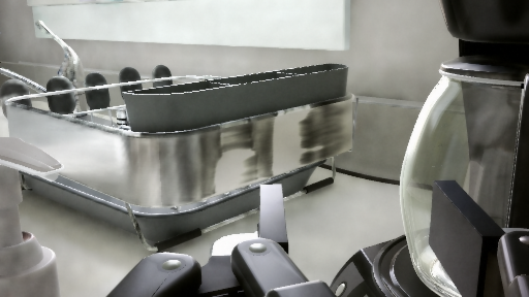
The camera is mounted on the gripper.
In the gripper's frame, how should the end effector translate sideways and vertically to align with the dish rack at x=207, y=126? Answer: In the gripper's own frame, pointing the fingers straight at the dish rack at x=207, y=126 calls for a shift of 7.6cm to the left and 6.2cm down.
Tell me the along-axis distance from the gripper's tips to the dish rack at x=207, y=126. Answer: 31.8cm along the approach axis.
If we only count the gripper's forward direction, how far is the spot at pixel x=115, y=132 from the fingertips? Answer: It's 31.0cm.
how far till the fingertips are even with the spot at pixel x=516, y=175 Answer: 4.9cm or so.
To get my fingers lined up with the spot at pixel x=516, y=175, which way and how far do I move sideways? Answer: Looks like 7.4cm to the right.
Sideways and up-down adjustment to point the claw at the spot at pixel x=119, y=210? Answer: The offset is 16.3cm to the left and 14.6cm down.
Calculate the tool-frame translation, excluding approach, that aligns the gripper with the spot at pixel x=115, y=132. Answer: In the gripper's own frame, pointing the fingers straight at the spot at pixel x=115, y=132 calls for a shift of 15.7cm to the left and 6.5cm down.
